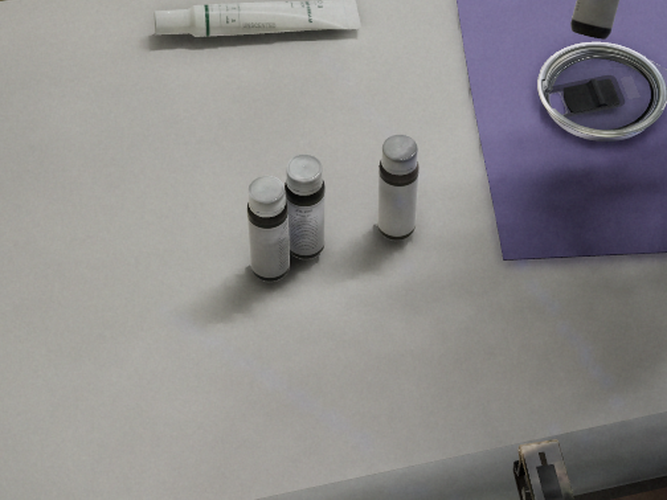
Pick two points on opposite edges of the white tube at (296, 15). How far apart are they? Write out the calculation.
Real size ≈ 10.9 cm
Endpoints: (205, 20), (358, 13)
Size in pixels = √((358 - 205)² + (20 - 13)²) = 153 px
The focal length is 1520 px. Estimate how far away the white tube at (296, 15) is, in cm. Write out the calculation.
Depth = focal length · real size / size in pixels = 1520 · 10.9 / 153 = 108.3 cm
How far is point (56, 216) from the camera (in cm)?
97.1
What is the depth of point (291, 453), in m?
0.859
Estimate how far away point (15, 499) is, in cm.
84.4
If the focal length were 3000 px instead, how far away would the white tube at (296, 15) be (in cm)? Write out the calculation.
Depth = focal length · real size / size in pixels = 3000 · 10.9 / 153 = 213.7 cm
